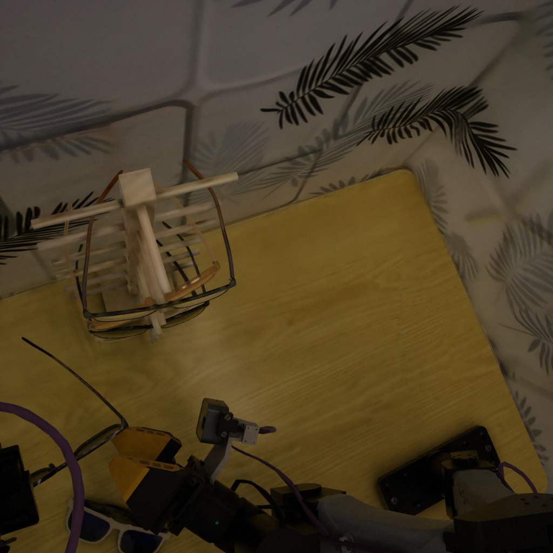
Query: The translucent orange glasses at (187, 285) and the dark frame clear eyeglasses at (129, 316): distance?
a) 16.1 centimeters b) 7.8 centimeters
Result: b
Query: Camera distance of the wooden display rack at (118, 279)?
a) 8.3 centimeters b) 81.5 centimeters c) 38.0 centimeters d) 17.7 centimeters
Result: b
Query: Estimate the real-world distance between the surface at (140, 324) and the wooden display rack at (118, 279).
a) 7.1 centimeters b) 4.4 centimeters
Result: a
